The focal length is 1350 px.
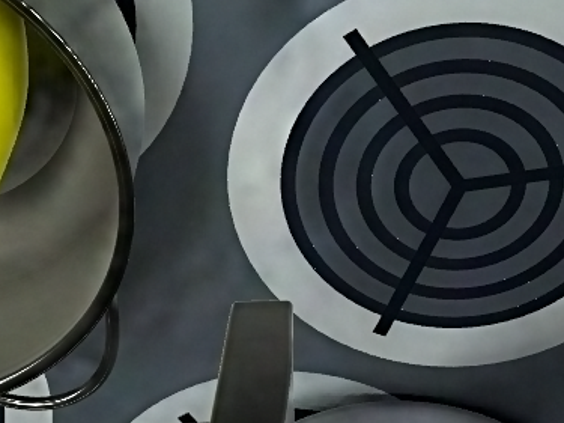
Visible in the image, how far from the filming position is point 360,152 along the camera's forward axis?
13.22 inches

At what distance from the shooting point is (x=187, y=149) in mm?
337

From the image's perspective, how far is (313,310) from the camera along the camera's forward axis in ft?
1.193

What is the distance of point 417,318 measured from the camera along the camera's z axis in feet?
1.193

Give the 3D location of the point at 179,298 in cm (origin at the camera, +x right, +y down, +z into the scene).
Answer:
(-2.7, 2.3, 36.3)

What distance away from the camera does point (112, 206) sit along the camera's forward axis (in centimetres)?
33.1

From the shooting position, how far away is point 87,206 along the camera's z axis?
0.339m

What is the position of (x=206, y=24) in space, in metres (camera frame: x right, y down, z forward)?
(-0.018, -0.044, 0.318)

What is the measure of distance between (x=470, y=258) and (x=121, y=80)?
0.369 feet

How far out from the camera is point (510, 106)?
1.073 ft

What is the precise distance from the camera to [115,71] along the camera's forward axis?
28.6 cm

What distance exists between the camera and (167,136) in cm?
33.5

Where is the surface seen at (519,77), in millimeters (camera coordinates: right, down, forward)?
(57, -32, 323)
